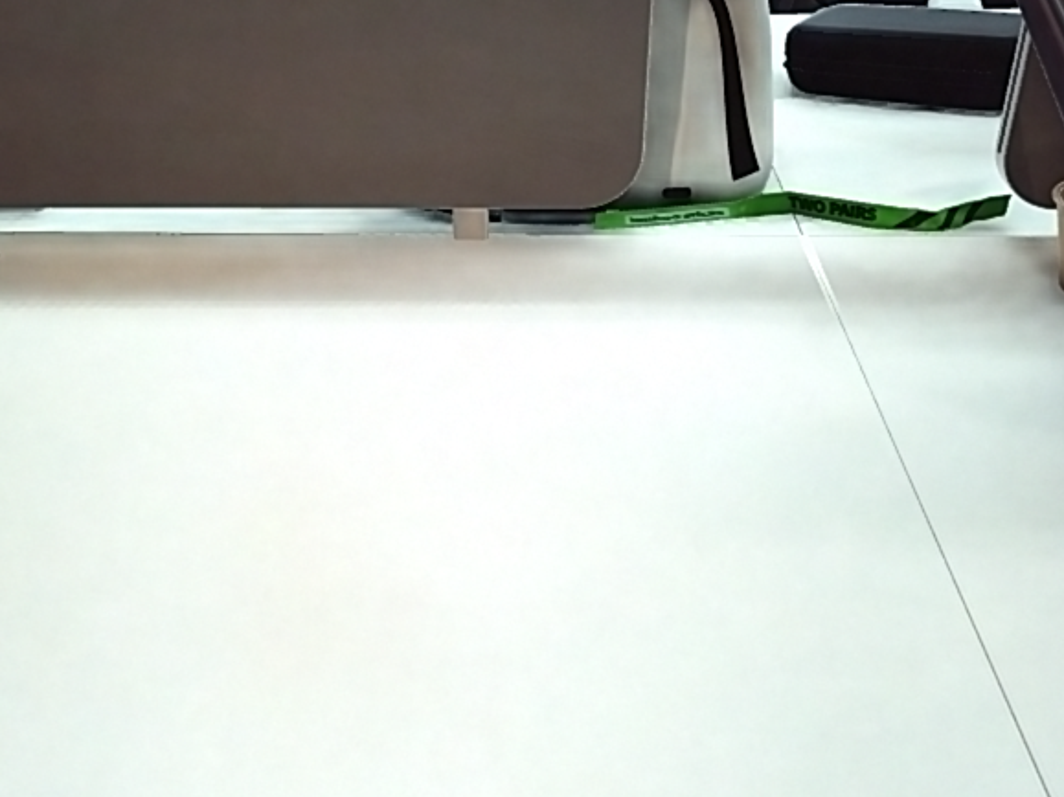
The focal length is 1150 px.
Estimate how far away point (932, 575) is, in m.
0.40
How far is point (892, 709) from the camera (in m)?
0.35
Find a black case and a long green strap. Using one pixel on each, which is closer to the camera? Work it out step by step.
Black case: pixel (950, 70), depth ≈ 89.7 cm
Long green strap: pixel (849, 210), depth ≈ 70.3 cm
Depths: 70.3 < 89.7
Closer to the camera: long green strap
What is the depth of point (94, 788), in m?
0.34
